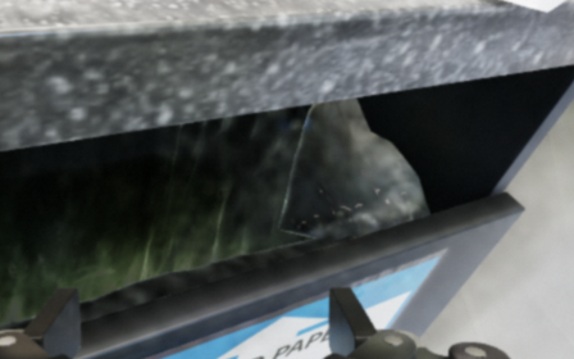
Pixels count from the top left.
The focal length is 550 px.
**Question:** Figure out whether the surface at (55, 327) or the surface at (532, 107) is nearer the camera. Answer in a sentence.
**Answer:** It looks like the surface at (55, 327) is nearer.

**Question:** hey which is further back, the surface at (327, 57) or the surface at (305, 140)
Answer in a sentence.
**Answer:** The surface at (305, 140) is the farther one.

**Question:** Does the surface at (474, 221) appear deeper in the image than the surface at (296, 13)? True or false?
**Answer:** True

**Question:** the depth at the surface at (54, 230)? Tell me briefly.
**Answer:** Roughly 720mm from the viewpoint.

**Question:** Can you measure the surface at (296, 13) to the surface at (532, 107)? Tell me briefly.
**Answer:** Straight line: 296mm.

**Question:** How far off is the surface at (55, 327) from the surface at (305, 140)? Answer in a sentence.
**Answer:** I'd say 315mm.

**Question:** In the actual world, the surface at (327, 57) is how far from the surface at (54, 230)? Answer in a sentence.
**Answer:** They're about 643mm apart.

